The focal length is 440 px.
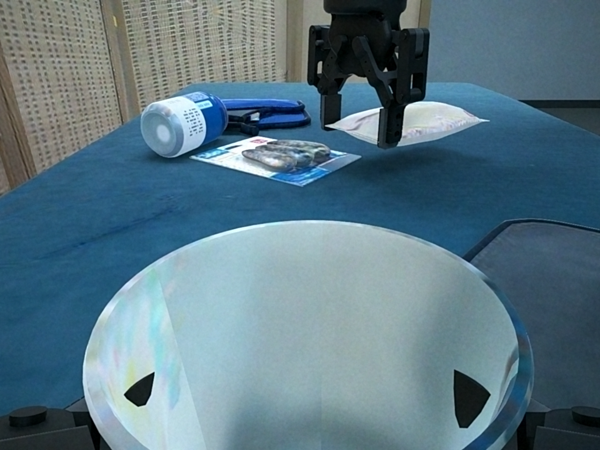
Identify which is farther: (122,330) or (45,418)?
(122,330)

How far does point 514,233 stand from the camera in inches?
13.35

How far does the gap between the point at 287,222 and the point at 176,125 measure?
421mm

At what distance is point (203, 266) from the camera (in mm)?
113

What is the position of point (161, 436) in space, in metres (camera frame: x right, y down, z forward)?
(-0.032, 0.048, 0.101)

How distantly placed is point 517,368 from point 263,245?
6.9 cm

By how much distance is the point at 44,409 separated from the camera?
6.7 cm

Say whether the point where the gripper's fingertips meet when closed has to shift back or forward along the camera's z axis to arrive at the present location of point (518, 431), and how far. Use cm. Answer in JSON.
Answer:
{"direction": "back", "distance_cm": 3.7}

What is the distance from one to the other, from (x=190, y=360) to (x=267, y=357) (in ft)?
0.09

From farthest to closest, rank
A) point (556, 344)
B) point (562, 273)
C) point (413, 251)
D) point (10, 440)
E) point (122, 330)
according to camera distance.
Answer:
point (562, 273) > point (556, 344) > point (413, 251) > point (122, 330) > point (10, 440)

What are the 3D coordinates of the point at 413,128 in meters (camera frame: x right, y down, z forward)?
(0.111, -0.095, 0.434)

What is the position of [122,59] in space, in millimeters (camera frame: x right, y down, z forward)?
(-443, -414, 1103)

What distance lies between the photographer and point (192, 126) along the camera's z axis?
522 millimetres

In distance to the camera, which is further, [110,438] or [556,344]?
[556,344]

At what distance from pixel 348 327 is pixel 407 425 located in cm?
3.1

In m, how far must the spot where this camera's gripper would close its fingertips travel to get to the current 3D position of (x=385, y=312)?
0.03

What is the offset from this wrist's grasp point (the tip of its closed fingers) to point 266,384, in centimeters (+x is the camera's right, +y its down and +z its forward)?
(-1.1, 0.3, 2.4)

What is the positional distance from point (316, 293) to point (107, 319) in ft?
0.20

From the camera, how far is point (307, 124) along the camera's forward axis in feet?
2.27

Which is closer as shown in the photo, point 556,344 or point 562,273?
point 556,344

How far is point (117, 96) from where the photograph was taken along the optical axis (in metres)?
1.12

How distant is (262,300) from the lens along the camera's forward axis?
0.412 ft

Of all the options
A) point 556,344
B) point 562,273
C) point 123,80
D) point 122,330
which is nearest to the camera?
point 122,330

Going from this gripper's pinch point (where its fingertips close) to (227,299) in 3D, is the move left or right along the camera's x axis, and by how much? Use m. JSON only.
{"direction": "left", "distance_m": 0.021}

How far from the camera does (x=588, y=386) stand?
0.656 ft

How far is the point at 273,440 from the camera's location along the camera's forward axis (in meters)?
0.14

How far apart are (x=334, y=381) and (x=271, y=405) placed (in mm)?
21
